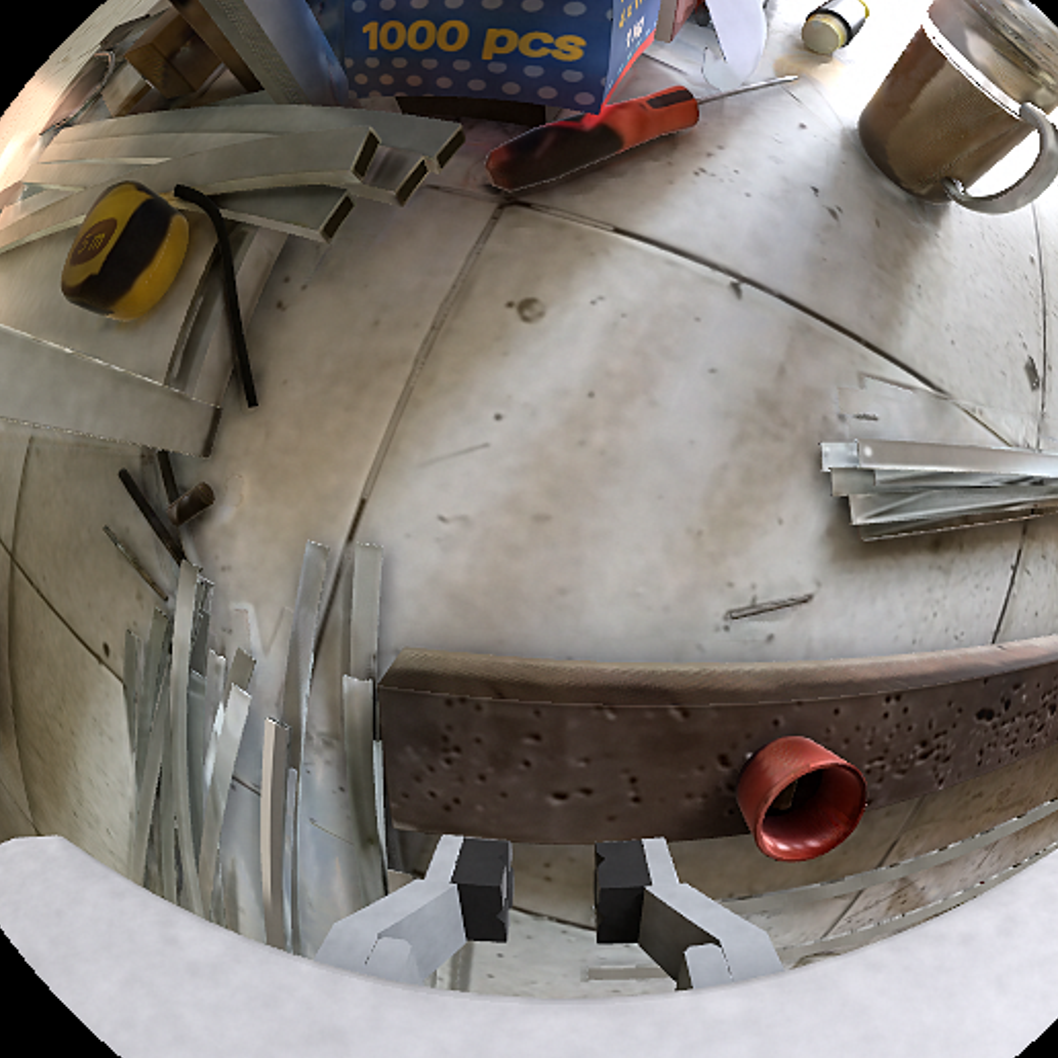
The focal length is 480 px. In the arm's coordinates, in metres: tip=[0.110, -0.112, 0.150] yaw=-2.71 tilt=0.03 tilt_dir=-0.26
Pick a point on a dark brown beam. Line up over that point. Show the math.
Dark brown beam: pixel (542, 735)
Where the gripper would land: (562, 744)
Offset right in the picture ~ -0.007 m
Offset up in the picture ~ 0.004 m
Picture right, in the arm's axes = (cos(yaw), sin(yaw)) = (cos(-2.71), sin(-2.71)) = (-0.908, -0.418)
Picture up, in the arm's axes = (-sin(yaw), cos(yaw)) = (0.418, -0.908)
Move = offset right * picture right + offset up * picture up = -0.007 * (-0.908, -0.418) + 0.004 * (0.418, -0.908) = (0.008, -0.001) m
Goal = tip + move = (0.110, -0.112) + (0.008, -0.001) = (0.118, -0.113) m
Length of the move = sqrt(0.008**2 + (-0.001)**2) = 0.008 m
Lined up to begin with (within 0.02 m)? 0.008 < 0.02, so yes
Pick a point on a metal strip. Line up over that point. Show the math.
Metal strip: pixel (267, 829)
Where the gripper would land: (562, 744)
Offset right in the picture ~ -0.145 m
Offset up in the picture ~ -0.076 m
Picture right, in the arm's axes = (cos(yaw), sin(yaw)) = (cos(-2.71), sin(-2.71)) = (-0.908, -0.418)
Picture up, in the arm's axes = (-sin(yaw), cos(yaw)) = (0.418, -0.908)
Move = offset right * picture right + offset up * picture up = -0.145 * (-0.908, -0.418) + (-0.076) * (0.418, -0.908) = (0.100, 0.130) m
Goal = tip + move = (0.110, -0.112) + (0.100, 0.130) = (0.210, 0.018) m
Length of the move = sqrt(0.100**2 + 0.130**2) = 0.164 m
Lined up to begin with (within 0.02 m)? 0.164 >= 0.02, so no
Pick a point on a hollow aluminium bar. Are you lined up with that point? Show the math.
Hollow aluminium bar: pixel (294, 156)
Where the gripper would land: (562, 744)
Offset right in the picture ~ -0.099 m
Offset up in the picture ~ 0.208 m
Picture right, in the arm's axes = (cos(yaw), sin(yaw)) = (cos(-2.71), sin(-2.71)) = (-0.908, -0.418)
Picture up, in the arm's axes = (-sin(yaw), cos(yaw)) = (0.418, -0.908)
Move = offset right * picture right + offset up * picture up = -0.099 * (-0.908, -0.418) + 0.208 * (0.418, -0.908) = (0.177, -0.147) m
Goal = tip + move = (0.110, -0.112) + (0.177, -0.147) = (0.287, -0.259) m
Length of the move = sqrt(0.177**2 + (-0.147)**2) = 0.230 m
Lined up (within 0.02 m)? 0.230 >= 0.02, so no
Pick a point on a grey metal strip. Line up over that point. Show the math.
Grey metal strip: pixel (128, 669)
Where the gripper would land: (562, 744)
Offset right in the picture ~ -0.247 m
Offset up in the picture ~ -0.010 m, after correcting for the viewing angle (in raw pixels, the point is above the landing spot)
Picture right, in the arm's axes = (cos(yaw), sin(yaw)) = (cos(-2.71), sin(-2.71)) = (-0.908, -0.418)
Picture up, in the arm's axes = (-sin(yaw), cos(yaw)) = (0.418, -0.908)
Move = offset right * picture right + offset up * picture up = -0.247 * (-0.908, -0.418) + (-0.010) * (0.418, -0.908) = (0.220, 0.112) m
Goal = tip + move = (0.110, -0.112) + (0.220, 0.112) = (0.330, 0.000) m
Length of the move = sqrt(0.220**2 + 0.112**2) = 0.247 m
Lined up to begin with (within 0.02 m)? 0.247 >= 0.02, so no
